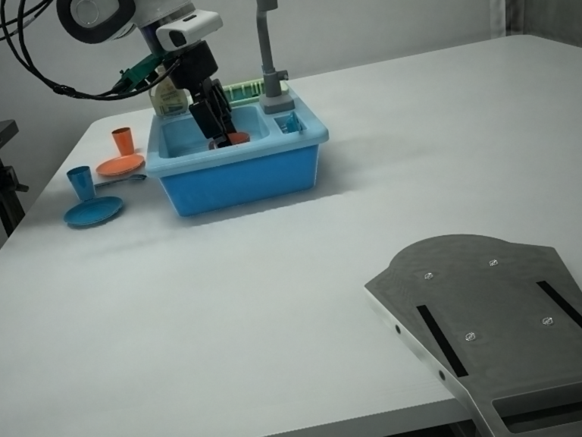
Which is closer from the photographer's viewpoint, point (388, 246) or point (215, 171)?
point (388, 246)

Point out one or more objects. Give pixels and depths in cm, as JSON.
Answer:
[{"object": "orange toy saucer", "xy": [110, 166], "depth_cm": 107.3}, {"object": "blue toy tumbler", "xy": [83, 193], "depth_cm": 92.8}, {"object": "grey toy faucet", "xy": [273, 103], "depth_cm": 87.4}, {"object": "blue toy saucer", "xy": [105, 206], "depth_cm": 88.8}, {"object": "orange toy tumbler", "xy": [123, 136], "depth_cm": 110.6}]

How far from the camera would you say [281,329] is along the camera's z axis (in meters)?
0.538

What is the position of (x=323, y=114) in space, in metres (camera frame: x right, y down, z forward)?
(0.069, -0.223, 1.160)

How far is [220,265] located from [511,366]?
358 millimetres

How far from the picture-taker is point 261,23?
855 mm

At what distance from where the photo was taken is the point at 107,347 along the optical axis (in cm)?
55.3

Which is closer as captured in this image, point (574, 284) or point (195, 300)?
point (574, 284)

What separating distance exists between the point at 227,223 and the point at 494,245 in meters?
0.361

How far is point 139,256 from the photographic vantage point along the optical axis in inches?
28.43

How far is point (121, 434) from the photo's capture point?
44.6cm

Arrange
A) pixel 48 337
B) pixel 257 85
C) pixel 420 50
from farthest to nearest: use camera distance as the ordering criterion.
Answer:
pixel 420 50
pixel 257 85
pixel 48 337

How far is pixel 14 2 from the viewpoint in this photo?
1.325 meters

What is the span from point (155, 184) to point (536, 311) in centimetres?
67.4

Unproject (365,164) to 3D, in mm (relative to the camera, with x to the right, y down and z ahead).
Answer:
(121, -89, 881)

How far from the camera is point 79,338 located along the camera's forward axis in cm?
57.5

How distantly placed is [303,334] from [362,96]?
2.700 ft

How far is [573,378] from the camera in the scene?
1.336ft
